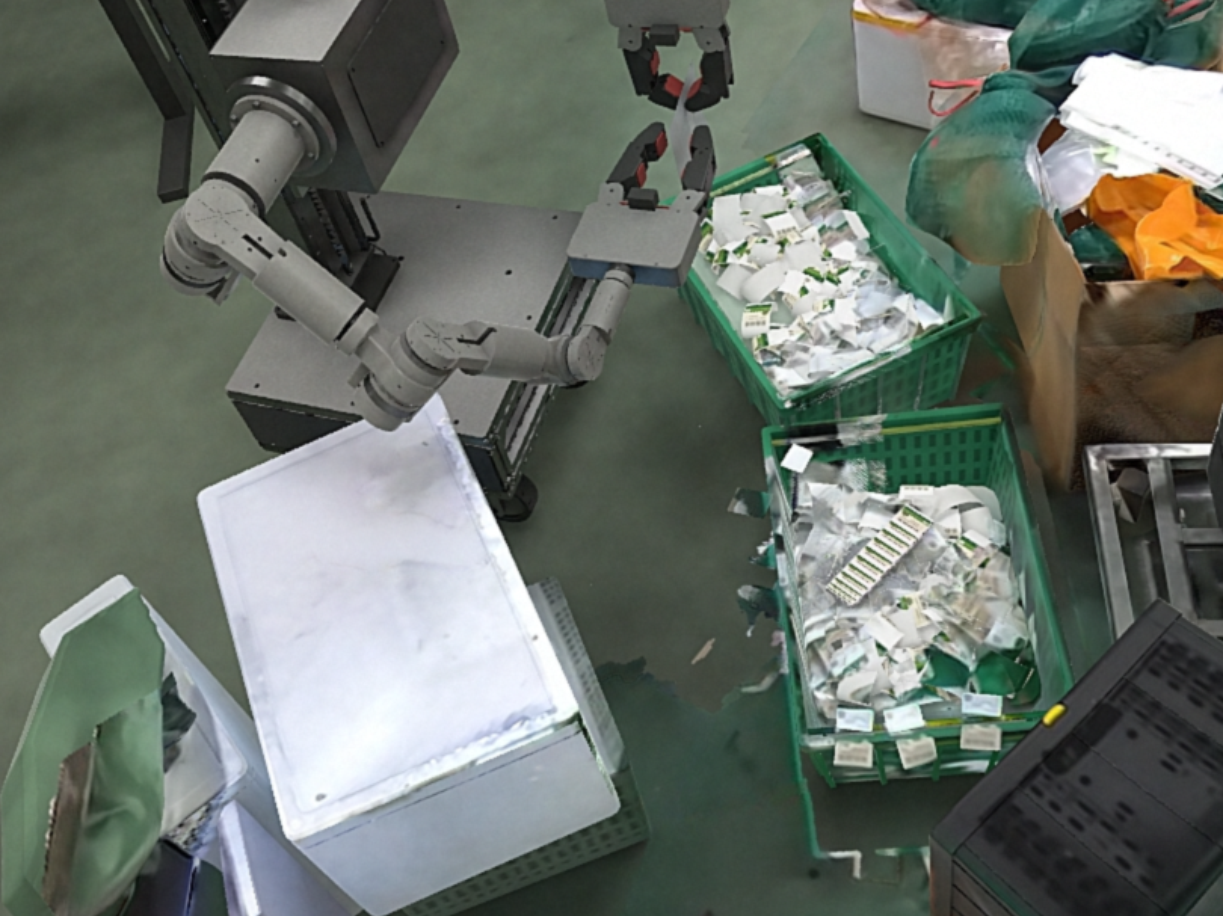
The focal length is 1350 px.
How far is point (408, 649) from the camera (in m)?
1.744
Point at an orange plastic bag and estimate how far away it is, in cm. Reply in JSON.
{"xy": [1178, 236], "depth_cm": 195.2}
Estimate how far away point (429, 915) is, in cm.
211.8
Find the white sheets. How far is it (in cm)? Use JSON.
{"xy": [1211, 132], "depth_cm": 202.4}
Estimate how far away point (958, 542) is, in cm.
211.2
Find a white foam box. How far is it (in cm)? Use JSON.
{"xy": [372, 551], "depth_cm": 185.2}
